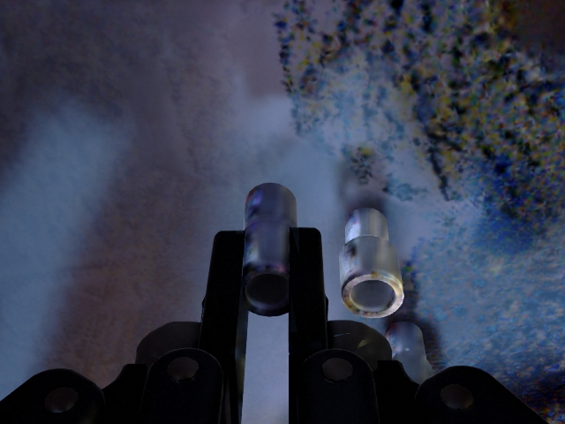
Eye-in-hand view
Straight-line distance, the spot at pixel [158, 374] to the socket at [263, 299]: 3.8 cm.
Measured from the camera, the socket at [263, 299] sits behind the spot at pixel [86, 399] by 3.8 cm.
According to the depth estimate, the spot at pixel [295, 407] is 13.5 cm from the camera.
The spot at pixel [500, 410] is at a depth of 11.2 cm.
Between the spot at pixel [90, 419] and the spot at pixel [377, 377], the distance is 4.6 cm.
